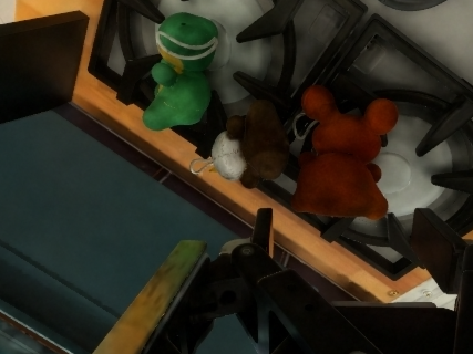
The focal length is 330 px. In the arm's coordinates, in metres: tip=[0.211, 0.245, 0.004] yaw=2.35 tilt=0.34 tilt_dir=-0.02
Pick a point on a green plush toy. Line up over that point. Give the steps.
Green plush toy: at (182, 31)
Going straight down, the gripper lands at: (341, 210)
Gap right in the picture: about -0.090 m
Gap up in the picture: about 0.083 m
Picture right, in the arm's axes = (cos(yaw), sin(yaw)) = (cos(2.35), sin(2.35)) = (-0.703, 0.711)
Picture up, in the arm's axes = (-sin(yaw), cos(yaw)) = (-0.711, -0.703)
Move = gap right * picture right + gap up * picture up = -0.090 * (-0.703, 0.711) + 0.083 * (-0.711, -0.703) = (0.004, -0.122) m
Target = tip + move = (0.211, 0.245) + (0.004, -0.122) = (0.215, 0.123) m
Distance to move = sqrt(0.004^2 + (-0.122)^2) = 0.122 m
Lined up before the move (within 0.02 m)? 0.122 >= 0.02, so no
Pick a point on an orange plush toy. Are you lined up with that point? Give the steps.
Orange plush toy: at (340, 155)
Going straight down, the gripper lands at: (341, 210)
Gap right in the picture: about -0.003 m
Gap up in the picture: about 0.024 m
Picture right, in the arm's axes = (cos(yaw), sin(yaw)) = (cos(2.35), sin(2.35)) = (-0.703, 0.711)
Picture up, in the arm's axes = (-sin(yaw), cos(yaw)) = (-0.711, -0.703)
Move = gap right * picture right + gap up * picture up = -0.003 * (-0.703, 0.711) + 0.024 * (-0.711, -0.703) = (-0.015, -0.019) m
Target = tip + move = (0.211, 0.245) + (-0.015, -0.019) = (0.196, 0.226) m
Distance to move = sqrt((-0.015)^2 + (-0.019)^2) = 0.024 m
Lined up (within 0.02 m)? 0.024 >= 0.02, so no
